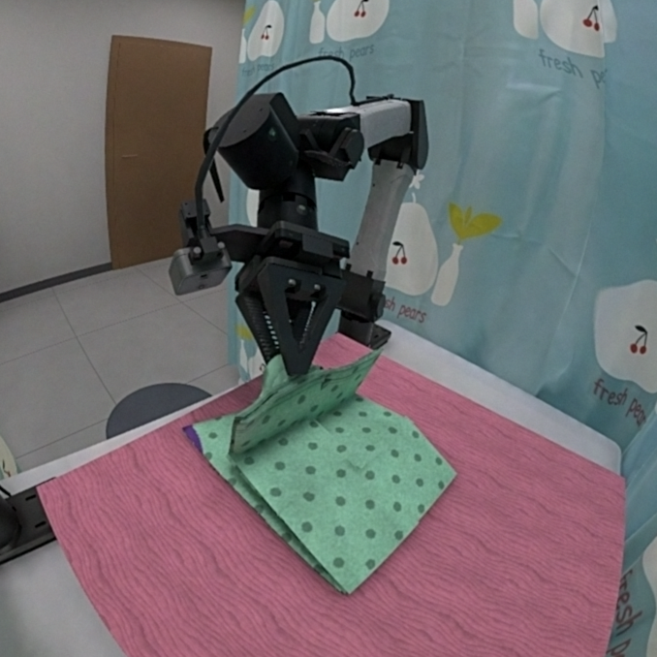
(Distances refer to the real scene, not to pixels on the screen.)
- est. distance the point at (377, 168) to the point at (456, 528): 50.7 centimeters.
- distance between the point at (278, 289) and the point at (98, 591): 26.8 centimeters.
- depth at the point at (278, 289): 24.1 centimeters.
- the point at (376, 511) to the point at (150, 444) straight line: 21.8 centimeters.
- the point at (456, 528) camera distance: 25.8 centimeters.
